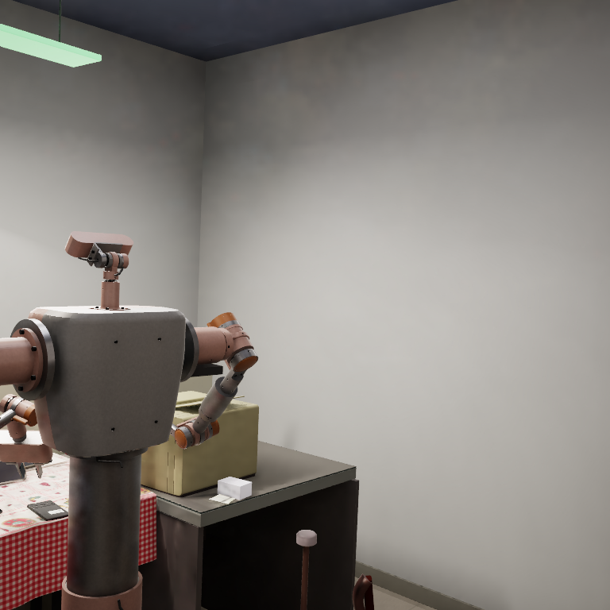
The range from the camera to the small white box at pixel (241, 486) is 7.3 ft.
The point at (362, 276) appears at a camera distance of 11.6 ft.
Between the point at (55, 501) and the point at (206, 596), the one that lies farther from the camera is the point at (206, 596).
